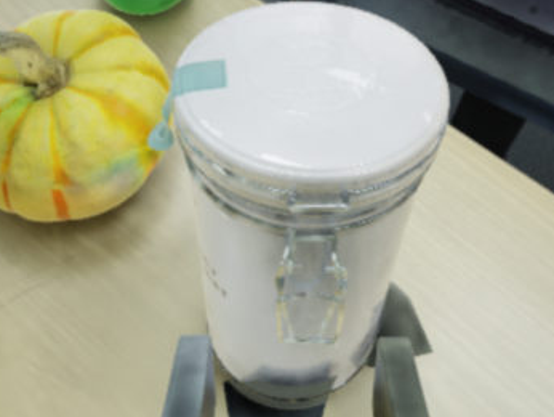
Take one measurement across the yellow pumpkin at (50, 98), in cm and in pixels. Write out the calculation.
Real size ~ 12.0 cm
Edge pixels: (41, 221), (58, 11)
Apparent size = sqrt((58 - 41)**2 + (221 - 11)**2) = 211 px
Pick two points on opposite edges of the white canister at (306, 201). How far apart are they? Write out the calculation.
Real size ~ 9.7 cm
Edge pixels: (148, 147), (403, 234)
Apparent size = sqrt((403 - 148)**2 + (234 - 147)**2) = 269 px
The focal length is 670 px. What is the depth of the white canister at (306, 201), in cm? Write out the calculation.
Depth = focal length * real size / apparent size = 670 * 9.7 / 269 = 24.2 cm
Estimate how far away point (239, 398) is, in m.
0.346
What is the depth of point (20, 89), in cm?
35.6
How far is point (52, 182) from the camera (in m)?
0.343
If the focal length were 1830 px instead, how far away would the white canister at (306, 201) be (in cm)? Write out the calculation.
Depth = focal length * real size / apparent size = 1830 * 9.7 / 269 = 66.0 cm
